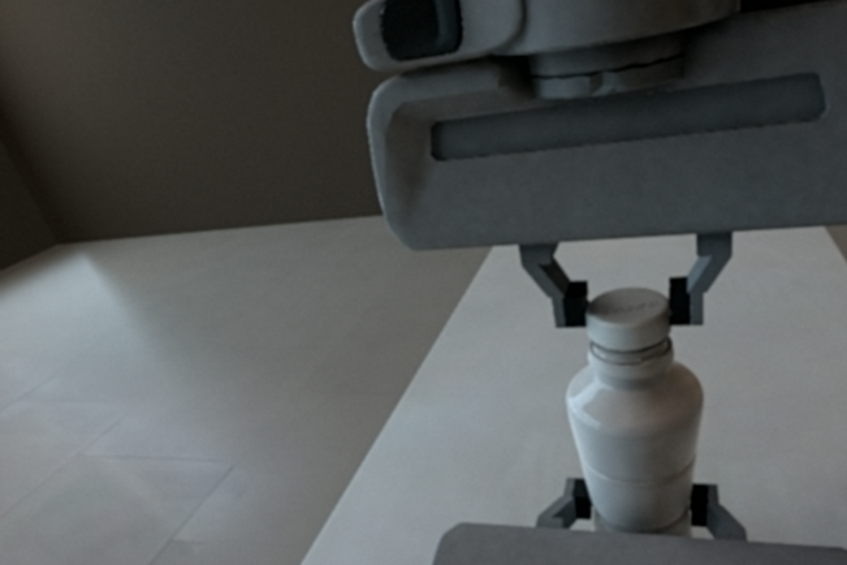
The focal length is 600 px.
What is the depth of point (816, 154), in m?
0.208
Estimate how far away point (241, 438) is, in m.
1.826
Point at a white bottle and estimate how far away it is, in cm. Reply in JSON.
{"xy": [644, 486], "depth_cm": 29.1}
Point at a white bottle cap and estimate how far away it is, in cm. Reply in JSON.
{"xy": [606, 324], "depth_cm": 26.5}
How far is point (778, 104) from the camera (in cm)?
20.6
